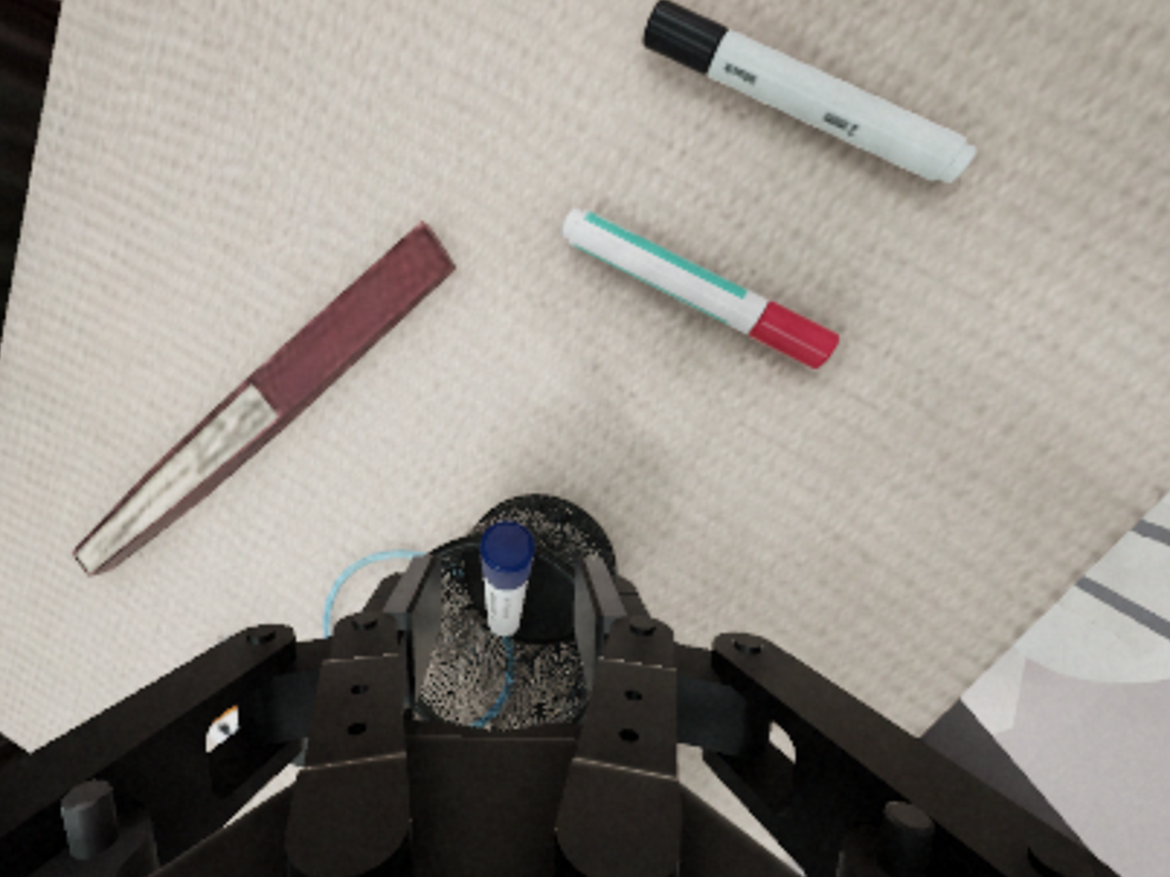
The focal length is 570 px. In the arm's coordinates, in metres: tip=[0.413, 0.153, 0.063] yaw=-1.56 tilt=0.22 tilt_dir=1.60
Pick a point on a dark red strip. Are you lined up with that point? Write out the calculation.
Dark red strip: at (283, 405)
Where the gripper would land: (531, 558)
Gap right in the picture ≈ -0.175 m
Gap up in the picture ≈ 0.031 m
Picture right, in the arm's axes = (cos(yaw), sin(yaw)) = (cos(-1.56), sin(-1.56)) = (0.011, -1.000)
Picture up, in the arm's axes = (-sin(yaw), cos(yaw)) = (1.000, 0.011)
Move = gap right × picture right + gap up × picture up = -0.175 × (0.011, -1.000) + 0.031 × (1.000, 0.011) = (0.029, 0.175) m
Target = tip + move = (0.413, 0.153) + (0.029, 0.175) = (0.442, 0.328) m
Length of the move = √(0.029² + 0.175²) = 0.177 m
Lined up (within 0.02 m)? 0.177 ≥ 0.02, so no
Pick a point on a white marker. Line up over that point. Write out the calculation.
White marker: at (872, 123)
Where the gripper would land: (531, 558)
Gap right in the picture ≈ 0.112 m
Gap up in the picture ≈ 0.152 m
Picture right, in the arm's axes = (cos(yaw), sin(yaw)) = (cos(-1.56), sin(-1.56)) = (0.011, -1.000)
Picture up, in the arm's axes = (-sin(yaw), cos(yaw)) = (1.000, 0.011)
Move = gap right × picture right + gap up × picture up = 0.112 × (0.011, -1.000) + 0.152 × (1.000, 0.011) = (0.153, -0.110) m
Target = tip + move = (0.413, 0.153) + (0.153, -0.110) = (0.566, 0.043) m
Length of the move = √(0.153² + (-0.110)²) = 0.188 m
Lined up before the move (within 0.02 m)? 0.188 ≥ 0.02, so no
